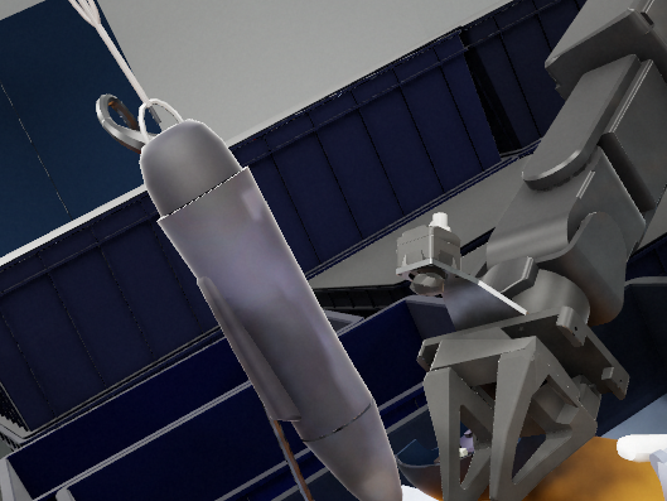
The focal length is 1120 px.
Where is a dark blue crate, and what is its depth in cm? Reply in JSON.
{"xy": [23, 353], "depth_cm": 222.7}
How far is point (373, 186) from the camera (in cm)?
252.5
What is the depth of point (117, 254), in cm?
229.5
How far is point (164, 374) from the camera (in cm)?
221.1
